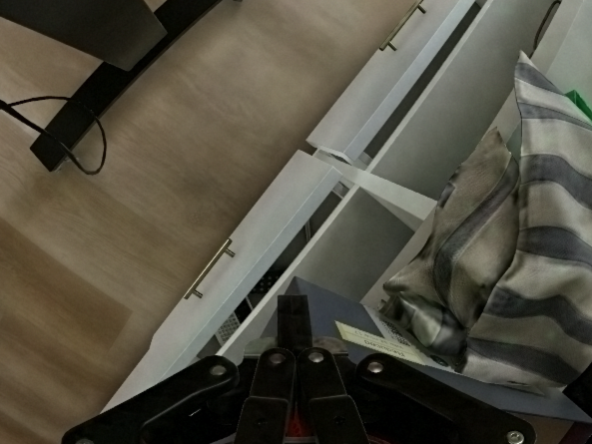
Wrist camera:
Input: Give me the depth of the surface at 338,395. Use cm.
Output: 9.9
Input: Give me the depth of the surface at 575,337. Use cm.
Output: 21.3
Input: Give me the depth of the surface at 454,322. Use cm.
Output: 23.6
